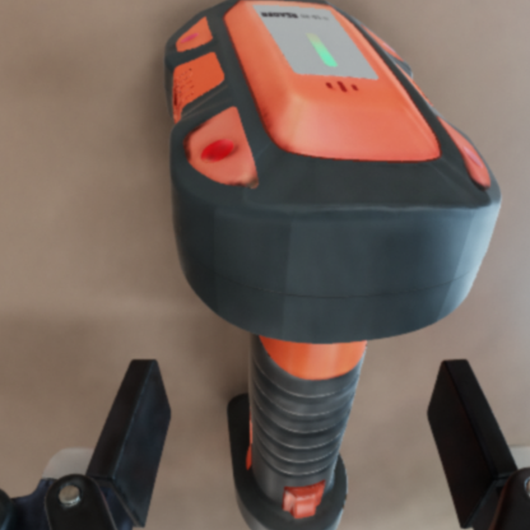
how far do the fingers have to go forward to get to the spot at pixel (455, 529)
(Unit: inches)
4.9 in
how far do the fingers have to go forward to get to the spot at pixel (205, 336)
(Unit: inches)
2.4 in
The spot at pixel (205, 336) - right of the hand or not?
no
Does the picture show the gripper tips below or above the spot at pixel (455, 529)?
above
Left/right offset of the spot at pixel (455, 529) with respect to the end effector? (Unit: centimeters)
right: 18.9 cm
